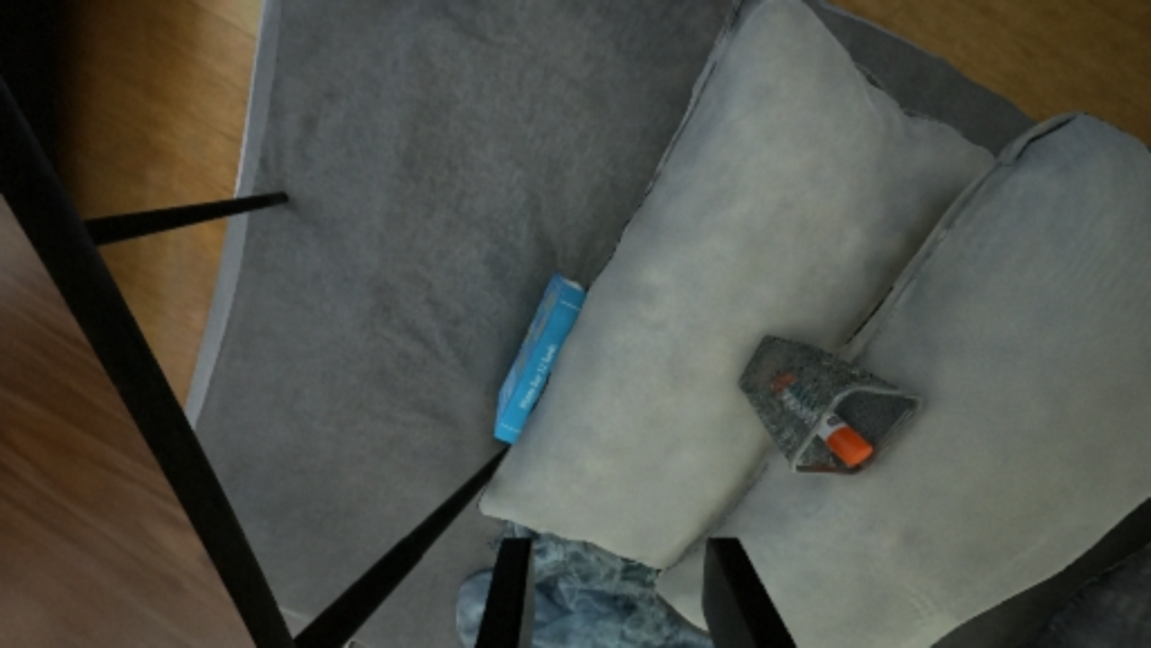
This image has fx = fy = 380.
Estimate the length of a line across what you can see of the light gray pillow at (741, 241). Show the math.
True size ~ 64.4 cm
Endpoints: (523, 525), (871, 72)
Apparent size = sqrt((871 - 523)**2 + (525 - 72)**2) = 571 px
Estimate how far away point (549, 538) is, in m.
0.73
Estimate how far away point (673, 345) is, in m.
0.42
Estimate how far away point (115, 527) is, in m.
0.17
